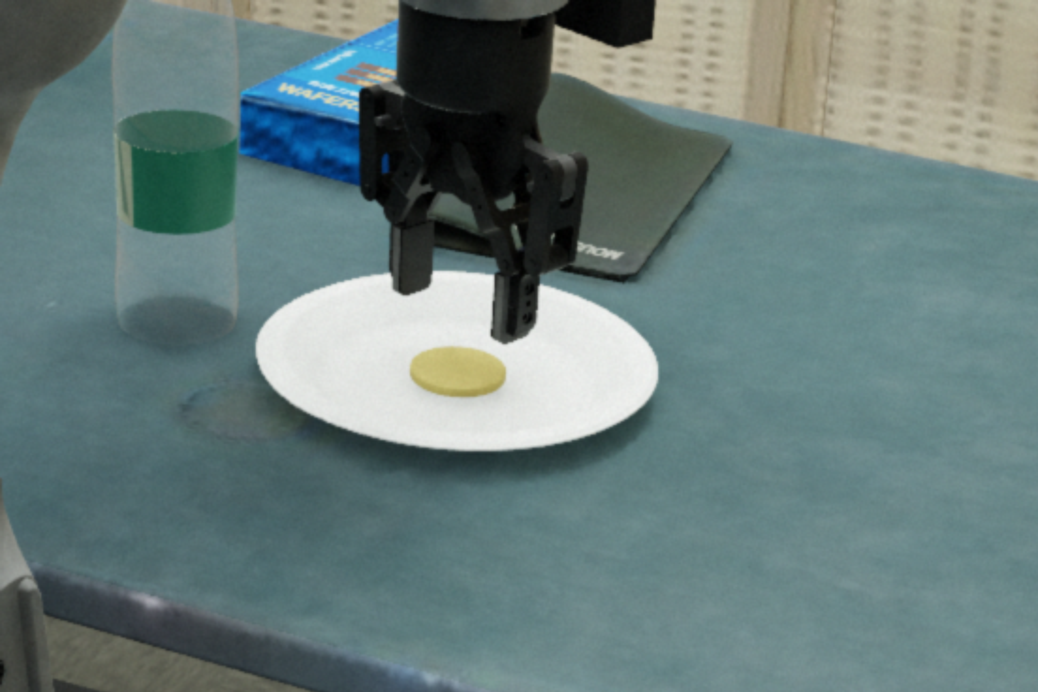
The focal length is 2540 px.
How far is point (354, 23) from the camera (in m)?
2.089
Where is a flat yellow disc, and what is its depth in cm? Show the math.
Pixel: (442, 378)
Edge pixels: (409, 371), (505, 371)
Span in the image = 505 - 409 = 96 px
Physical span ≈ 4.9 cm
Depth = focal length × physical span / span in the image = 2540 × 4.9 / 96 = 129.6 cm
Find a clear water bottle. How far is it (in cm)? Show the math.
Pixel: (158, 213)
Edge pixels: (115, 173), (236, 173)
Span in the image = 236 - 115 = 121 px
Physical span ≈ 6.0 cm
Depth = focal length × physical span / span in the image = 2540 × 6.0 / 121 = 126.0 cm
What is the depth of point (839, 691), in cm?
106.8
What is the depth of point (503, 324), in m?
1.253
